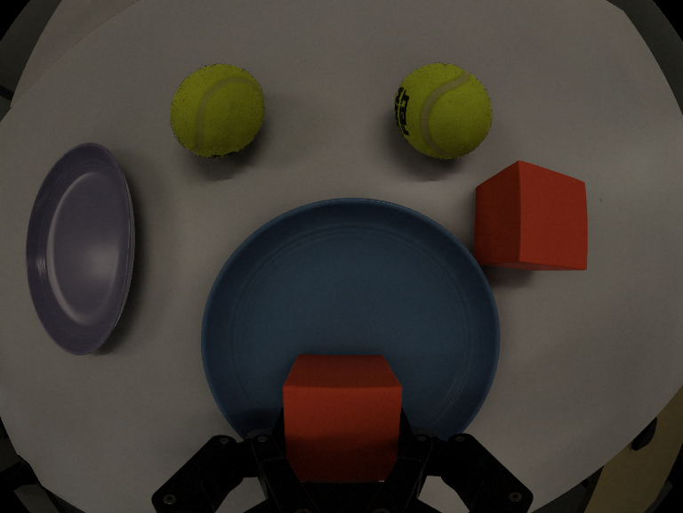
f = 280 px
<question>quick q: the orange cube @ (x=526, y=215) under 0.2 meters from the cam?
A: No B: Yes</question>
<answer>B</answer>
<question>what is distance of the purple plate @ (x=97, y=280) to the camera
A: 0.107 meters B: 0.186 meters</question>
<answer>B</answer>
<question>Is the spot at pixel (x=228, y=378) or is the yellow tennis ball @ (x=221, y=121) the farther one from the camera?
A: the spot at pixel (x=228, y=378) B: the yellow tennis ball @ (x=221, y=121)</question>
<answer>A</answer>
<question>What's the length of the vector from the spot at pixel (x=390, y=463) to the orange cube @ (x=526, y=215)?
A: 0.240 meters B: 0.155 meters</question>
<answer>B</answer>
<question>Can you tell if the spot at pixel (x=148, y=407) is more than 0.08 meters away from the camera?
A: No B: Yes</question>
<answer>B</answer>
